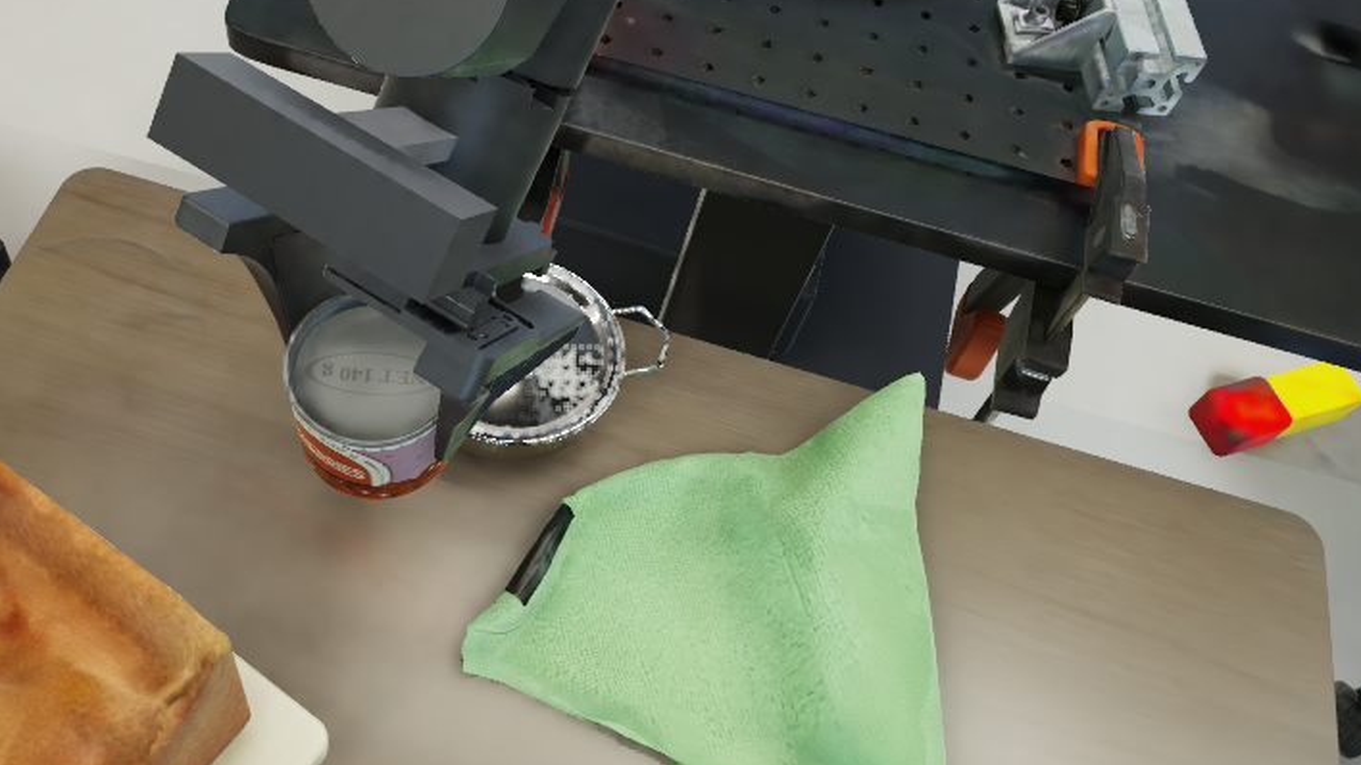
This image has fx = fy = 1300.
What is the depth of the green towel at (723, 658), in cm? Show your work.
Real size ≈ 18.4 cm
Edges: (492, 678), (934, 641)
Apparent size = √((934 − 492)² + (678 − 641)²) = 444 px
Distance = focal length × real size ÷ apparent size = 1300 × 18.4 ÷ 444 = 53.9 cm
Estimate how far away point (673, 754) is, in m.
0.515
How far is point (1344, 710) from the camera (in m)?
1.282
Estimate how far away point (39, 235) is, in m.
0.609
